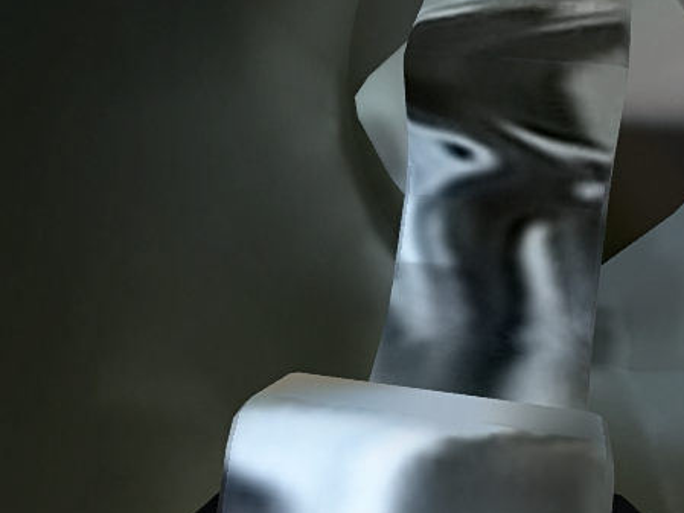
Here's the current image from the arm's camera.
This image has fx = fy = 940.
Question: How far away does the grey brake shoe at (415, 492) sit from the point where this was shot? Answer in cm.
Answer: 8.8 centimetres

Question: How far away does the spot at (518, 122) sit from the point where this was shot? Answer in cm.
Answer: 16.5 centimetres

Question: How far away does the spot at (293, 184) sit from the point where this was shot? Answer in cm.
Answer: 26.8 centimetres

